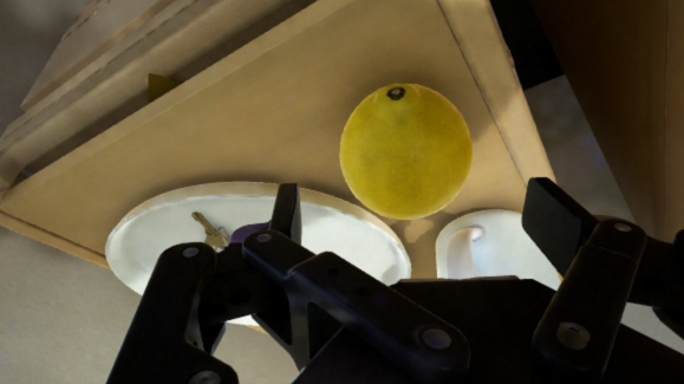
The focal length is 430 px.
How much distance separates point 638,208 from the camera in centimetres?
51.5

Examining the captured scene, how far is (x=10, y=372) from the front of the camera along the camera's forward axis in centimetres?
40.3

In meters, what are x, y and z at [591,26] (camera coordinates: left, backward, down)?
(-0.232, -0.402, -0.154)

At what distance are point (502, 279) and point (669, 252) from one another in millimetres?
53

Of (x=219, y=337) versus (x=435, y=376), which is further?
(x=219, y=337)

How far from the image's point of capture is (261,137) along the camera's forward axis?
0.268 meters

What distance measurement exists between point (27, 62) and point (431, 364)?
2.017ft

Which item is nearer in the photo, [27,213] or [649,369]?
[649,369]

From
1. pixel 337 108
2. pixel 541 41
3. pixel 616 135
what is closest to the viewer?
pixel 337 108

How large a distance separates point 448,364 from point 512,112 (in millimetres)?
206

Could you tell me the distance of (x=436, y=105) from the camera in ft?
0.656

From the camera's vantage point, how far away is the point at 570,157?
88.3 cm

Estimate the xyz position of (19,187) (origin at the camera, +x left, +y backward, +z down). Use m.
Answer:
(0.249, -0.329, -0.004)

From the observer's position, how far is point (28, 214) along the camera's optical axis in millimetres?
339

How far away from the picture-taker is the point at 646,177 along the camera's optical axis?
1.320 feet

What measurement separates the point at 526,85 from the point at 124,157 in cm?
97.1

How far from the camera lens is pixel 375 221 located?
12.56 inches

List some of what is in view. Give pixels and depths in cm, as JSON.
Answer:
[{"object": "yellow lemon", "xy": [397, 153], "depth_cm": 19.4}]
